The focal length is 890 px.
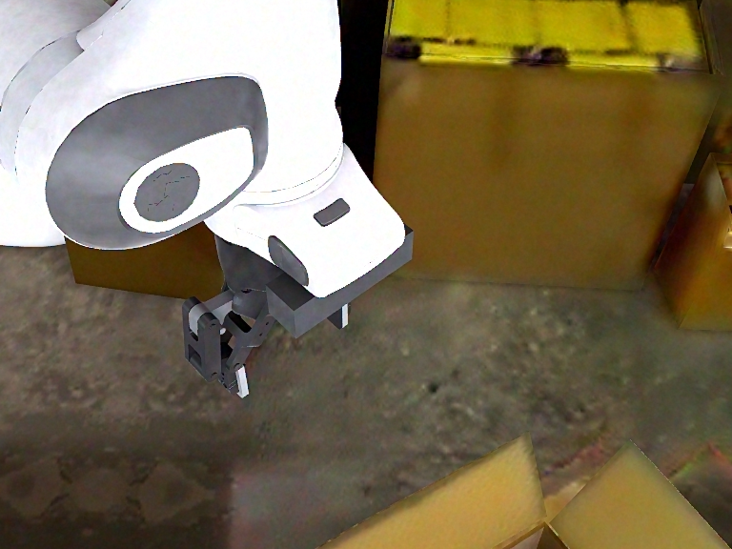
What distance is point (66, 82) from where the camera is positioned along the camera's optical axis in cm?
38.1

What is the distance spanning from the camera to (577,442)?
1450 mm

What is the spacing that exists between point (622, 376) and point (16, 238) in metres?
1.13

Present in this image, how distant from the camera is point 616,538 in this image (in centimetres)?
101.6

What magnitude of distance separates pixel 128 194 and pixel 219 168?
45 millimetres

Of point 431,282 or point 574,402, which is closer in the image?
point 574,402

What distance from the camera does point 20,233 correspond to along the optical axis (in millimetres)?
1661

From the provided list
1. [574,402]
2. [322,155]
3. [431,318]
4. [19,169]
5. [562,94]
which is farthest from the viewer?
[431,318]

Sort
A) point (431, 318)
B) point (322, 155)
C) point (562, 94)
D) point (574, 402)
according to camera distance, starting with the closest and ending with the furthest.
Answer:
point (322, 155), point (562, 94), point (574, 402), point (431, 318)

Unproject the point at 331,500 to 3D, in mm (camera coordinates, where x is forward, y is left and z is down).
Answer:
(1375, 54, 349)

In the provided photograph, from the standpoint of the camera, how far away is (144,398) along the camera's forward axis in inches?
58.89

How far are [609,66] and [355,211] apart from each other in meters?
1.02

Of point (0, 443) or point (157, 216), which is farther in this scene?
point (0, 443)

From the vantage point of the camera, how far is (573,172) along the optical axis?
1501 mm

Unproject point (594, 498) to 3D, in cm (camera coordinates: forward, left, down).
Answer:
(104.2, -26.6, 26.1)

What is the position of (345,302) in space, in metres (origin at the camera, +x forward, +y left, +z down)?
(0.516, 0.012, 0.016)

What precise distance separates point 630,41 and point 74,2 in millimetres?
1184

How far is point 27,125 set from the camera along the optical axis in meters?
0.39

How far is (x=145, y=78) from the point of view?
38.3 cm

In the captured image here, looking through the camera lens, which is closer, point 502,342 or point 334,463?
point 334,463

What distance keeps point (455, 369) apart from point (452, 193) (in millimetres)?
306

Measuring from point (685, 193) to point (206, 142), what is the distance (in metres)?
1.63

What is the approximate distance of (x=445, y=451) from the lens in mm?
1436
